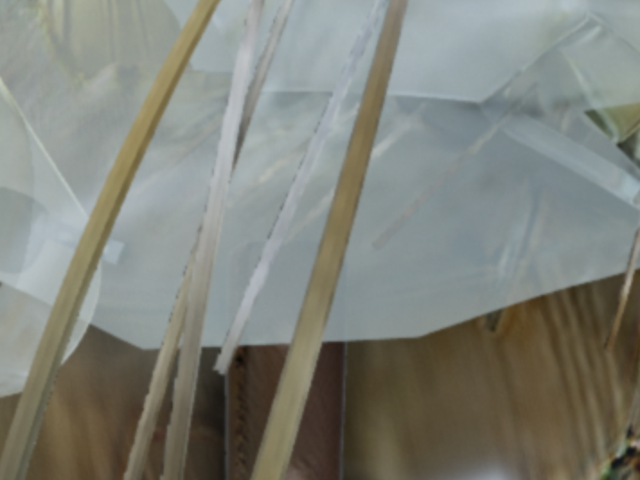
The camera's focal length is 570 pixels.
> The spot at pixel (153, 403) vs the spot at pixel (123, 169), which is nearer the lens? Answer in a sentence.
The spot at pixel (123, 169) is in front.
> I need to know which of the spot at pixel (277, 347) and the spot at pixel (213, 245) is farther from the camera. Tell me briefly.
Looks like the spot at pixel (277, 347).
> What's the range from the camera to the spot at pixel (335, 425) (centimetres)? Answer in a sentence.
It's roughly 14.0 cm from the lens.
